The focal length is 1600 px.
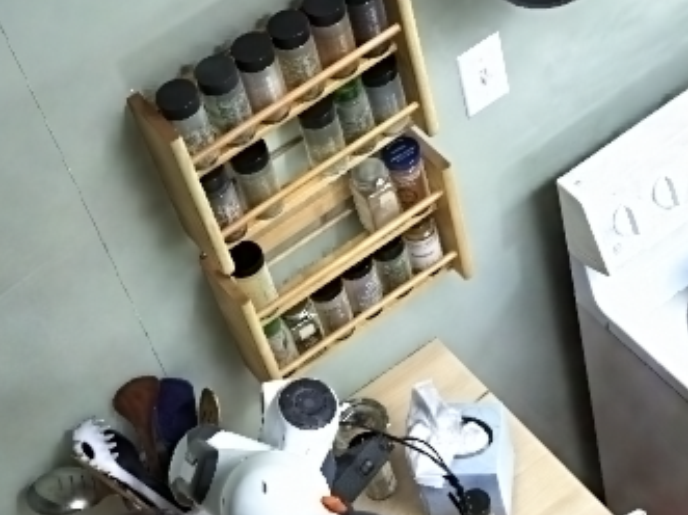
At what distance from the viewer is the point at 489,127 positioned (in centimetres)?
217.9

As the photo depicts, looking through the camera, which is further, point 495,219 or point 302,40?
point 495,219

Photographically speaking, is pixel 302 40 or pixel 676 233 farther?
pixel 676 233

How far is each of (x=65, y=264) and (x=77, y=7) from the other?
13.36 inches

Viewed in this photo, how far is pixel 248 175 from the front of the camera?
186.0cm

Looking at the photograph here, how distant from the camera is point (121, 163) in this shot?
6.008ft

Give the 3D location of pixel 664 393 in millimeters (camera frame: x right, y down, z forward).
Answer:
(468, 199, 2320)

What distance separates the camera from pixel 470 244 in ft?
7.585

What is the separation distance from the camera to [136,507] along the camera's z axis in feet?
6.840

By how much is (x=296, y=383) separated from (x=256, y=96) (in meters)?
0.331

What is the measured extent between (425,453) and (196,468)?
418 millimetres

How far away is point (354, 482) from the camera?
6.512 feet

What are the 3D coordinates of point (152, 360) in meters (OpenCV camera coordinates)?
(-0.245, 0.132, 2.061)

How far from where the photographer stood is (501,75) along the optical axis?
2125mm

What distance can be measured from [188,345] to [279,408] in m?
0.292

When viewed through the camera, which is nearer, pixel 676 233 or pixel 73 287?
pixel 73 287

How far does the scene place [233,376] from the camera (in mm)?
2176
